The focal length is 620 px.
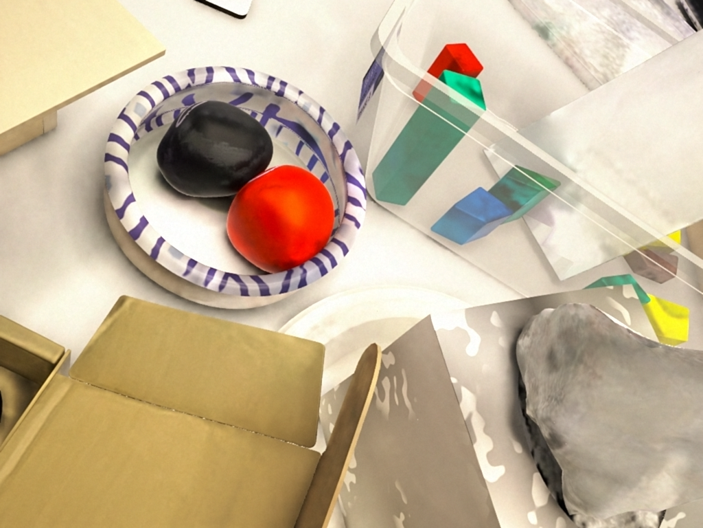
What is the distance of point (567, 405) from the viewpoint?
0.19m

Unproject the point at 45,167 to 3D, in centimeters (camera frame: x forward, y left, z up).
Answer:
(34.2, 16.9, 5.3)

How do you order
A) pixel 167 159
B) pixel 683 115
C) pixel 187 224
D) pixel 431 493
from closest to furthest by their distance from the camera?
pixel 431 493
pixel 167 159
pixel 187 224
pixel 683 115

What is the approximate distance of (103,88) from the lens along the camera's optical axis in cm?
37.8

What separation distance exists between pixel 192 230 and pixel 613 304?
227 mm

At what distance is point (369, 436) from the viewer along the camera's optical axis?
0.29m

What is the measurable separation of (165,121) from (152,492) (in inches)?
9.23

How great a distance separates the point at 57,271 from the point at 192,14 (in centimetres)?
21.4

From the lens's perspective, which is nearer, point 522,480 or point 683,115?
point 522,480

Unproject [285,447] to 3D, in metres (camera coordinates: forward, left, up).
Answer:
(0.228, 0.024, -0.068)

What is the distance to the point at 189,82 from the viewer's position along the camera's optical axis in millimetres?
352

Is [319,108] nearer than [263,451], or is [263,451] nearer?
[263,451]

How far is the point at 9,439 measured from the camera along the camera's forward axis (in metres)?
0.24

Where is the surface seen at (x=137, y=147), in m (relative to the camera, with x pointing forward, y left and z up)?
(0.367, 0.127, 0.069)

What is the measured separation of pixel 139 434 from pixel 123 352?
1.42 inches

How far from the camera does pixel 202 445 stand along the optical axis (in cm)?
23.2

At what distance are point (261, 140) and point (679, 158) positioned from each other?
282mm

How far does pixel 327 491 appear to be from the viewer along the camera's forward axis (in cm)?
18.7

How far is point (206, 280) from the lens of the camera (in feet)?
0.99

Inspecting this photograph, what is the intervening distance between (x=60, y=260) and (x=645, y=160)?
14.82 inches

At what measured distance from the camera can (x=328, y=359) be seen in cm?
35.0

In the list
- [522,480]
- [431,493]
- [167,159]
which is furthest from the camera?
[167,159]

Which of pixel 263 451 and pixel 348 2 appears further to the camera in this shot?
pixel 348 2
